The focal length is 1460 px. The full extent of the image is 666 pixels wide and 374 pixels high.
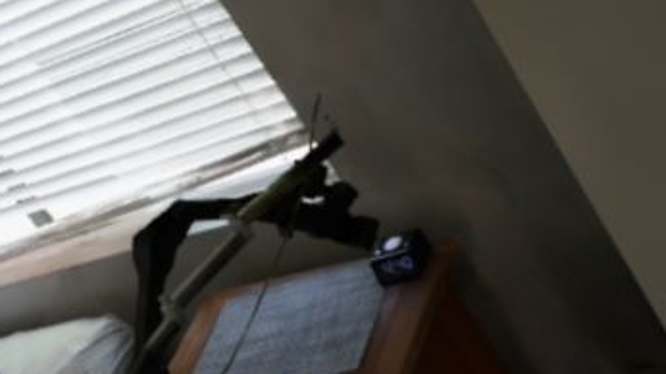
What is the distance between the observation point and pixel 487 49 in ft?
8.84

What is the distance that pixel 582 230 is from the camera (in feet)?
9.53

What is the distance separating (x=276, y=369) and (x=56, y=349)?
741 millimetres

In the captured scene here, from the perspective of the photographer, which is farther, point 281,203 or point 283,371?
point 283,371

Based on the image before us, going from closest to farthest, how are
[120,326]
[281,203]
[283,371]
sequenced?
[281,203]
[283,371]
[120,326]

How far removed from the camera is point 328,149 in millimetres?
2466

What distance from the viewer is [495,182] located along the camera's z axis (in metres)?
2.90

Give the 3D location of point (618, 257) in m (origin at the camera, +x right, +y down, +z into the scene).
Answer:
(0.555, 0.138, 2.920)

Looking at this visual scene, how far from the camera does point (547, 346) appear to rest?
314.9cm

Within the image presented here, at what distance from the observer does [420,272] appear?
285.4 centimetres

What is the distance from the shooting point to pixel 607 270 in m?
2.95

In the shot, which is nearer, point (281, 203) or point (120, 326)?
point (281, 203)

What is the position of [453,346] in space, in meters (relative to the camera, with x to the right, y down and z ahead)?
(0.236, 0.313, 2.909)

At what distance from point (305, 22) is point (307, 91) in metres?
0.17

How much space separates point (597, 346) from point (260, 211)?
1.00 meters

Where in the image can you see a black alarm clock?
[391, 257]

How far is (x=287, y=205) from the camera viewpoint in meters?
2.69

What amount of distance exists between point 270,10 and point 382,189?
0.46 meters
